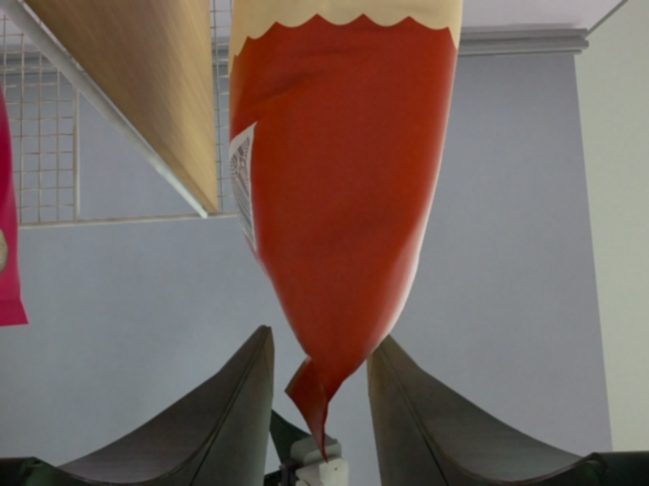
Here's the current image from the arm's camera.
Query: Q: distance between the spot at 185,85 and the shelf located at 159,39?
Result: Around 5.5 cm
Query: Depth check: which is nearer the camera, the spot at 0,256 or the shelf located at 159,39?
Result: The shelf located at 159,39
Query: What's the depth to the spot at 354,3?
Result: Around 12.3 cm
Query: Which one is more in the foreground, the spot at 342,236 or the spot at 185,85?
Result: The spot at 342,236
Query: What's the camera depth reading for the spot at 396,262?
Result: Around 11.3 cm
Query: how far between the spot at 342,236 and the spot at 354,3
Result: Around 5.3 cm
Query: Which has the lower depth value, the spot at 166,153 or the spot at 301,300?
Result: The spot at 301,300
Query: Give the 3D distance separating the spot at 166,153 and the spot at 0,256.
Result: Around 12.0 cm
